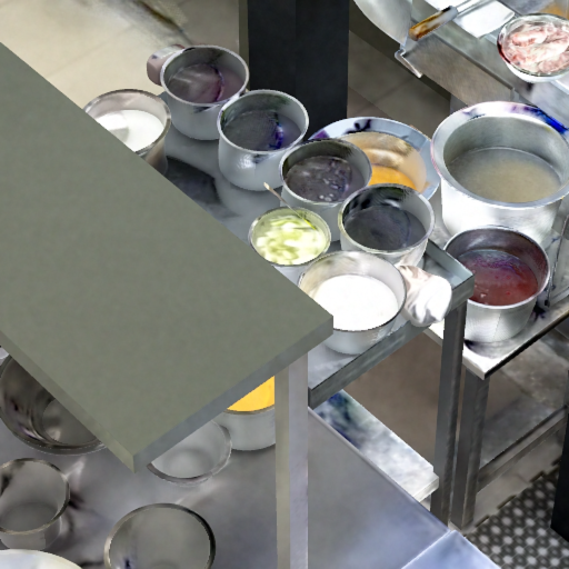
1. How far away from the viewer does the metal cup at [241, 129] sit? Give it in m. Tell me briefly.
It's about 3.54 metres away.
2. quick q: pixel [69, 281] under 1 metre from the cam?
No
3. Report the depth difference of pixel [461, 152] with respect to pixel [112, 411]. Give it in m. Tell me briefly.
Around 1.58 metres, I think.
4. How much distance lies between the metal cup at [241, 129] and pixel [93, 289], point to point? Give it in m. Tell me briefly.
Best guess: 1.18 metres.
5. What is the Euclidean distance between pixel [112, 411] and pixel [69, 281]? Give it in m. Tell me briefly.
That's roughly 0.21 metres.
